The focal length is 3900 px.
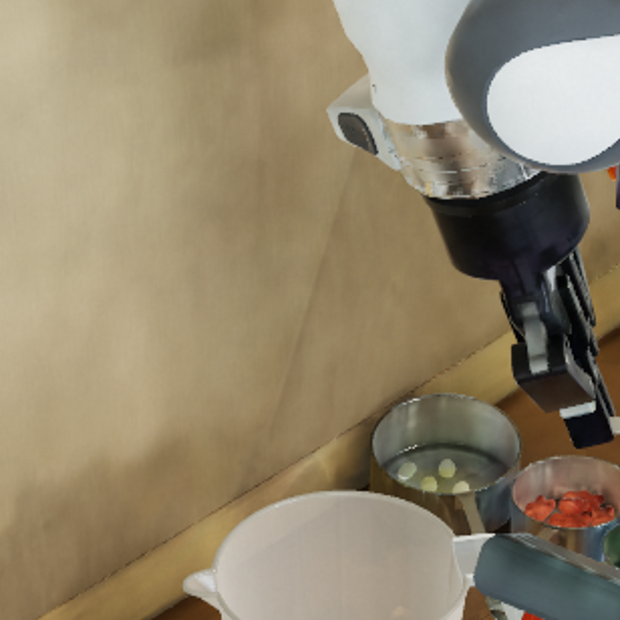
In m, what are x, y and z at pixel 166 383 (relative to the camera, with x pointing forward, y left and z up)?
(2.109, 0.078, -0.040)

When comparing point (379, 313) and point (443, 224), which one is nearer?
point (443, 224)

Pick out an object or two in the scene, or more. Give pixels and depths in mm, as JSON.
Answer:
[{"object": "plastic measuring pitcher", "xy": [288, 592], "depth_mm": 2079}]

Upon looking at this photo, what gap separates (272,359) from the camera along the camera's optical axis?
85.35 inches

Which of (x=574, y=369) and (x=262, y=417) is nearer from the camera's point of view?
(x=574, y=369)

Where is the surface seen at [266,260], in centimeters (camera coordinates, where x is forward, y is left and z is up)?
(213.6, 2.4, 2.7)

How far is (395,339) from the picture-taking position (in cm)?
224.2

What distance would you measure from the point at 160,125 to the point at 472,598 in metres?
0.338

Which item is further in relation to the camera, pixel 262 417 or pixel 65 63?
pixel 262 417

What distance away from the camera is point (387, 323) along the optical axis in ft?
7.322

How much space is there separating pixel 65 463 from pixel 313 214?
0.204 meters

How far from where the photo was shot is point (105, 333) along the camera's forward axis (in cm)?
206.0

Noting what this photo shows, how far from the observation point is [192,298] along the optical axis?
210.2cm

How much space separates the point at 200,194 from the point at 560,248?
0.249 metres

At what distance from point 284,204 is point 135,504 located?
183 mm

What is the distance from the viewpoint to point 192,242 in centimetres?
208.6

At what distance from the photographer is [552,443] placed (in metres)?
2.300

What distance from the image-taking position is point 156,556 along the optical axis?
7.054 feet
